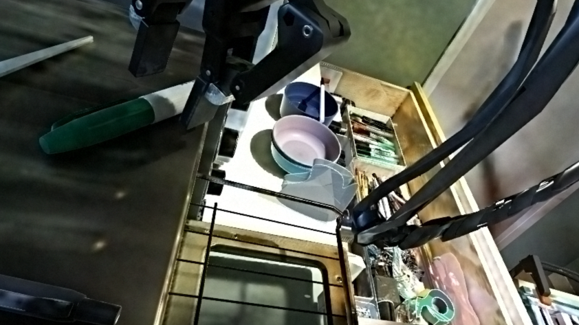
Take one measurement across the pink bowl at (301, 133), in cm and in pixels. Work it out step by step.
Physical span: about 11.6 cm
Opposite edges: (273, 125), (338, 157)
Apparent span = sqrt((338 - 273)^2 + (157 - 125)^2) = 72 px
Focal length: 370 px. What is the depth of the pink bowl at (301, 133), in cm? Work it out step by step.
Depth = focal length * physical span / apparent span = 370 * 11.6 / 72 = 59.6 cm
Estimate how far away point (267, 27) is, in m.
0.406
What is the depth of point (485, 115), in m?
0.095
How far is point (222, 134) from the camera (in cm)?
35.4
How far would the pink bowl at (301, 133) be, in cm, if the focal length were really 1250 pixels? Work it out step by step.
Depth = focal length * physical span / apparent span = 1250 * 11.6 / 72 = 201.4 cm
